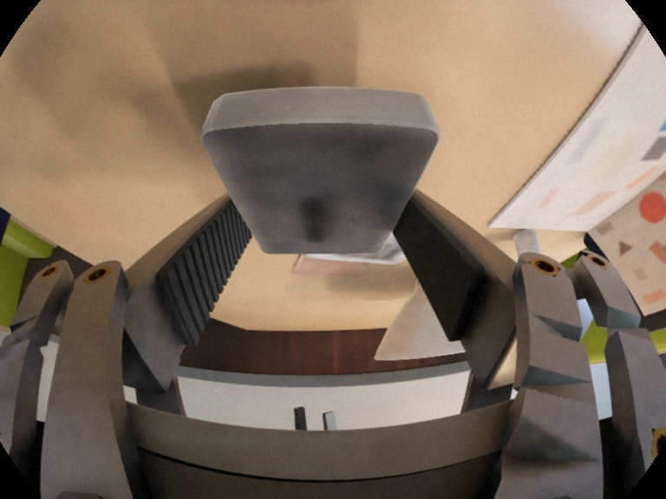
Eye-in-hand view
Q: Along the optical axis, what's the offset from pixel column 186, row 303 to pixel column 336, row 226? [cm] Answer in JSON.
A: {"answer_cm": 5.1}
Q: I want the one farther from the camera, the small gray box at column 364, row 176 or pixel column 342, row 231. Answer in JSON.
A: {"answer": "pixel column 342, row 231"}
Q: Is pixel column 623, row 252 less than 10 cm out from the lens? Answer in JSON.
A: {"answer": false}
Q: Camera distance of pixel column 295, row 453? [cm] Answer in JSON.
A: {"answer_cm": 1.8}
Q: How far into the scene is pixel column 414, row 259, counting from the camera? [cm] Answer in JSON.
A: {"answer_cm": 8.1}
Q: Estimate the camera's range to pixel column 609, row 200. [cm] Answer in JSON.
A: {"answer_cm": 13.6}
